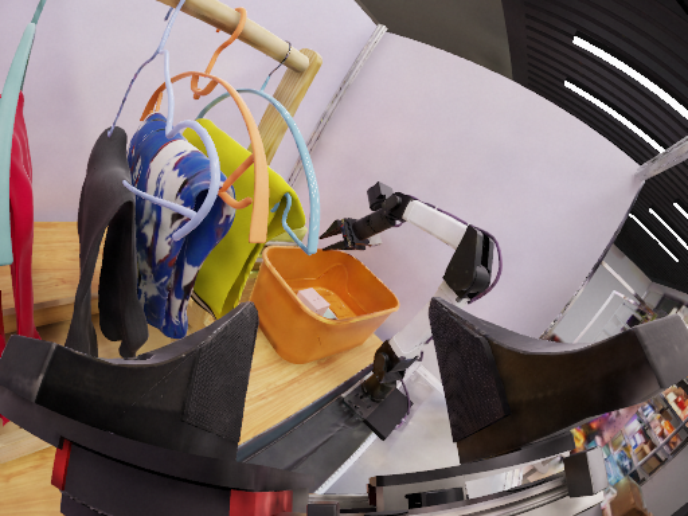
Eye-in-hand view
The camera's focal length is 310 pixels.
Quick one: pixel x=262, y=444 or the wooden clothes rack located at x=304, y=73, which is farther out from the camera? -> pixel x=262, y=444
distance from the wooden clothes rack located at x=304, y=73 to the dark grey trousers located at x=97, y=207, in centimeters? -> 32
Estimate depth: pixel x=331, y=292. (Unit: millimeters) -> 1020
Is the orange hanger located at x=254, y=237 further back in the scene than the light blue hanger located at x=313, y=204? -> no
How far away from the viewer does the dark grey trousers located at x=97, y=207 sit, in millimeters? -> 217
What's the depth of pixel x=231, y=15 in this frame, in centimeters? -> 24
